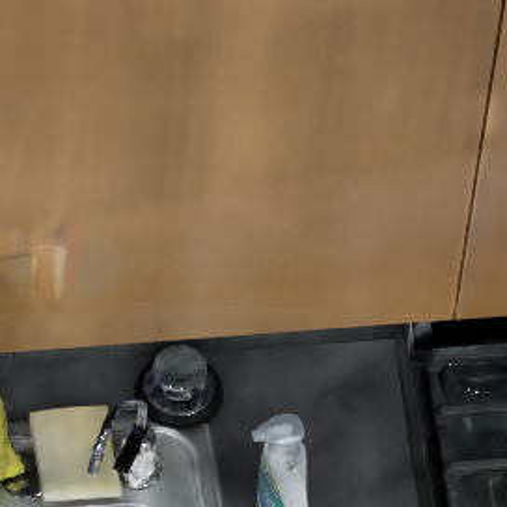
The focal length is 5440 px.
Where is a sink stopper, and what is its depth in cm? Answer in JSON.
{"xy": [176, 386], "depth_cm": 507.4}
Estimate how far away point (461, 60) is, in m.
4.241
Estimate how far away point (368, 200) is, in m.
4.401
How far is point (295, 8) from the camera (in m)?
4.160
